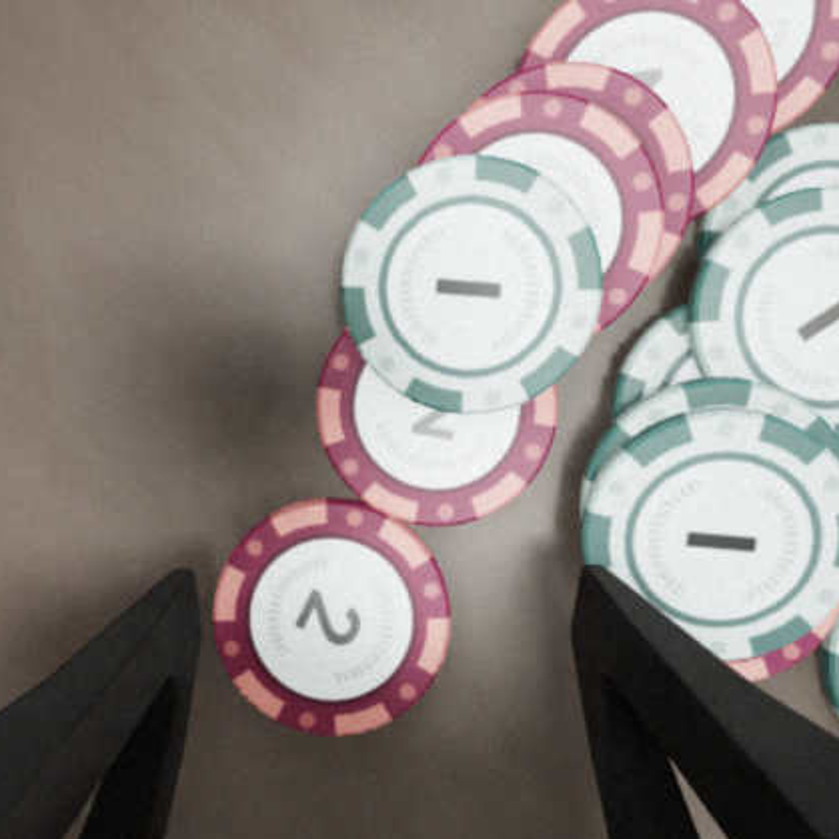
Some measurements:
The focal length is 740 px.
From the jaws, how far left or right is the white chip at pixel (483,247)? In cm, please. right: 1.4 centimetres
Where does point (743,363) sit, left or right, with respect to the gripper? right
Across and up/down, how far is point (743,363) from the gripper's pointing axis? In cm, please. right: 5.4 centimetres / up: 3.1 centimetres
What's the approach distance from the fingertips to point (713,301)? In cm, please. approx. 2.2 centimetres
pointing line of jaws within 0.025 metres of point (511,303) no
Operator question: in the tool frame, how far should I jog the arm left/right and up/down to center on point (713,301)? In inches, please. right: 1.9 inches / up: 1.6 inches
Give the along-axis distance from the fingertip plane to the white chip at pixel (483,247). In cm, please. approx. 2.4 centimetres
